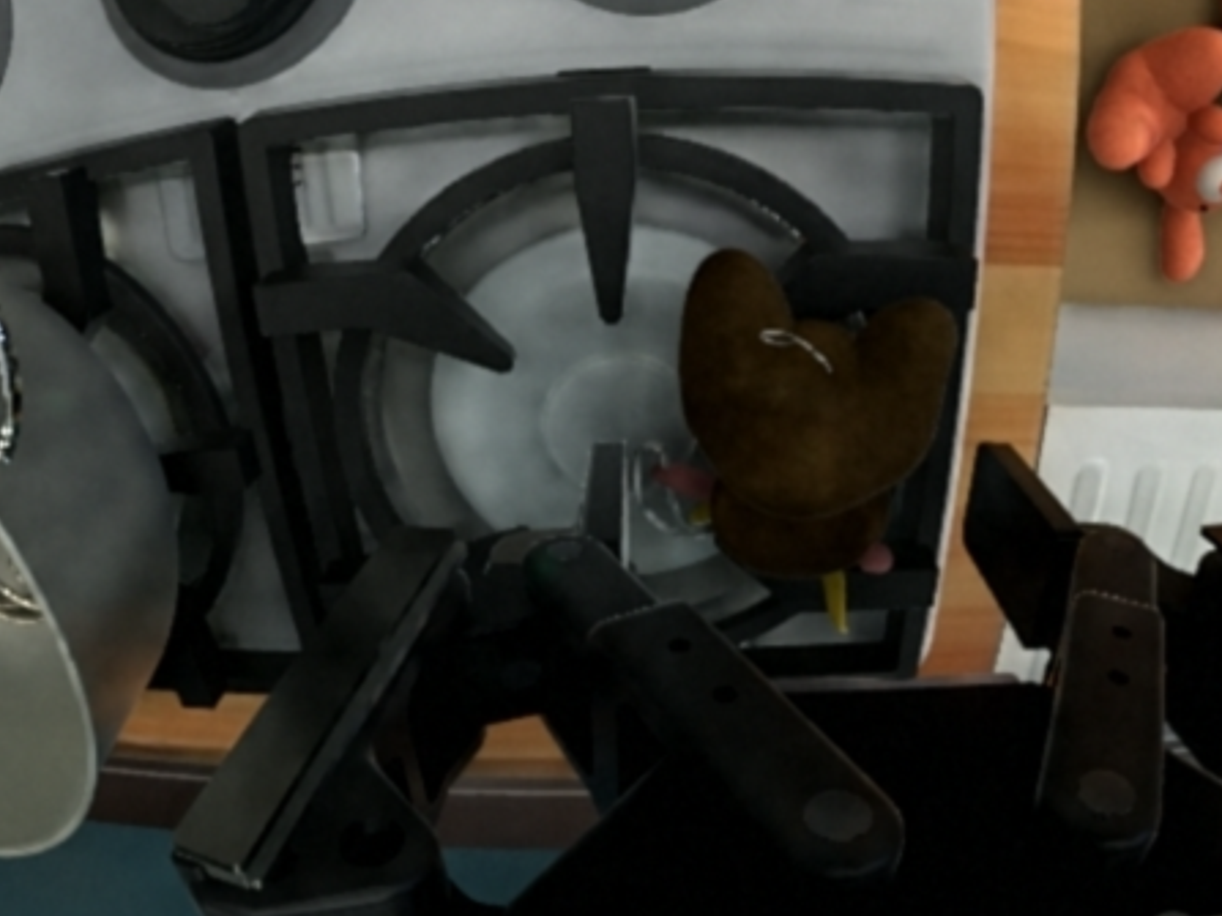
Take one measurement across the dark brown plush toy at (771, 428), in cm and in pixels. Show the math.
Physical size ~ 3.9 cm
Edge pixels: (678, 401), (915, 472)
Apparent size = sqrt((915 - 678)**2 + (472 - 401)**2) = 247 px
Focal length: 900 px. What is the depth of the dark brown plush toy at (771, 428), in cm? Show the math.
Depth = focal length * physical size / apparent size = 900 * 3.9 / 247 = 14.2 cm
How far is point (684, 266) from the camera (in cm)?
16.4
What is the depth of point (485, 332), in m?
0.16
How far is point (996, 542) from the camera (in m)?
0.15
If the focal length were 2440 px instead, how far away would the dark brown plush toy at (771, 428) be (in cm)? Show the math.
Depth = focal length * physical size / apparent size = 2440 * 3.9 / 247 = 38.5 cm
